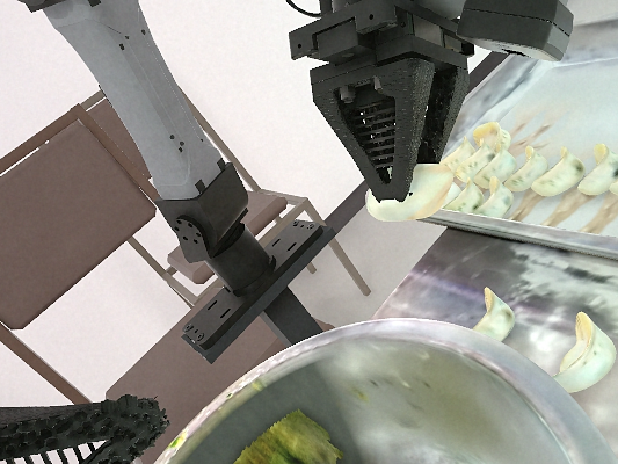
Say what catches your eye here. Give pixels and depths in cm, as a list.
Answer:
- dumpling (420, 205): 27.3 cm
- chair (55, 248): 100.9 cm

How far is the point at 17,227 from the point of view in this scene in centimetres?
97.2

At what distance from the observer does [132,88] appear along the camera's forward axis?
44.1 cm

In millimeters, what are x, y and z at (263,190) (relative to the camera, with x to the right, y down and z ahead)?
(-142, -130, 1592)

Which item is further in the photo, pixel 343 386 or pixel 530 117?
pixel 530 117

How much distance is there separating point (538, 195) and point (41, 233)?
0.907 metres

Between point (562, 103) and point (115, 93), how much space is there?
0.475 meters

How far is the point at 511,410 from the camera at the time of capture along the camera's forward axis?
24.0 cm

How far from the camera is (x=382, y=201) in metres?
0.281

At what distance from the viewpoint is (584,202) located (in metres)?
0.421

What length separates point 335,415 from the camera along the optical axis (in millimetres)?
339

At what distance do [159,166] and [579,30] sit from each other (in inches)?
20.20

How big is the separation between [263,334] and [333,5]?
0.675 meters

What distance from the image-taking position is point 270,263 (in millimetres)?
584

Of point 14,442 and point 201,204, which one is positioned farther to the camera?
point 201,204

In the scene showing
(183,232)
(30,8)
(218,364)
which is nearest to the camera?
(30,8)

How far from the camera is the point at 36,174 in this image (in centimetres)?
97.9

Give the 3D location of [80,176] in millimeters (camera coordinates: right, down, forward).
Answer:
(-456, -110, 1020)
